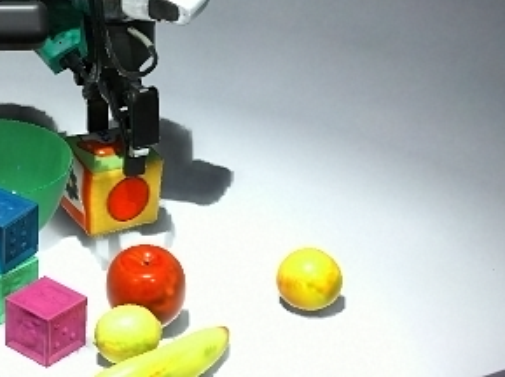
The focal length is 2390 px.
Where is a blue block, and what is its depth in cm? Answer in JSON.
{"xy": [11, 241], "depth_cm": 219.1}
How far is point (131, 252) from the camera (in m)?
2.193
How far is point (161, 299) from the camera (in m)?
2.173
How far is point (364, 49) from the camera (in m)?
2.719
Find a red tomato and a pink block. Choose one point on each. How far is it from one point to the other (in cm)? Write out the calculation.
Red tomato: pixel (149, 288), depth: about 216.8 cm
Pink block: pixel (34, 332), depth: about 215.6 cm
Offset across the image: about 11.1 cm
Depth offset = 216.8 - 215.6 = 1.2 cm
Total distance = sqrt(offset across the image^2 + depth offset^2) = sqrt(11.1^2 + 1.2^2) = 11.2 cm
